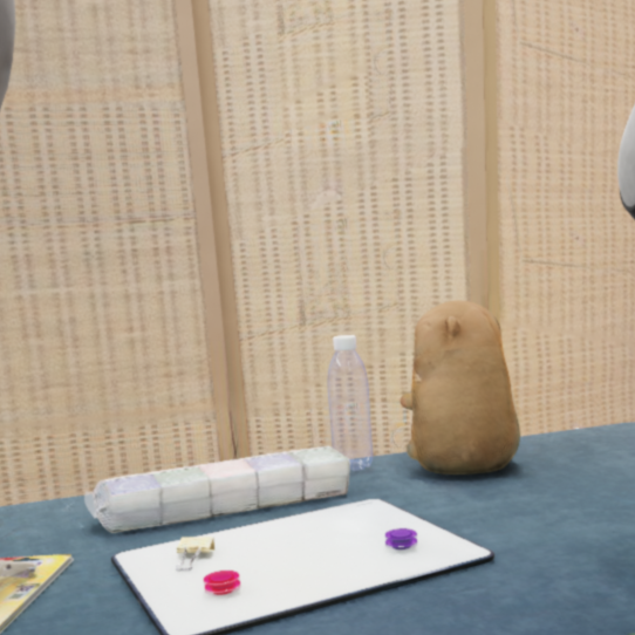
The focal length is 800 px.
Input: wondering how long the brown plush toy is
Output: 215 mm.
Input: Edge to edge, how wide is the brown plush toy?
Output: 142 mm.
Input: Farther one, the plastic bottle at 353,383 or the whiteboard at 350,537?
Output: The plastic bottle.
Input: Any idea how far the brown plush toy at 444,405 is from the plastic bottle at 353,383?
Output: 138 mm.
Input: Where along the depth axis is the brown plush toy, counting from the camera?
Output: 966 mm.
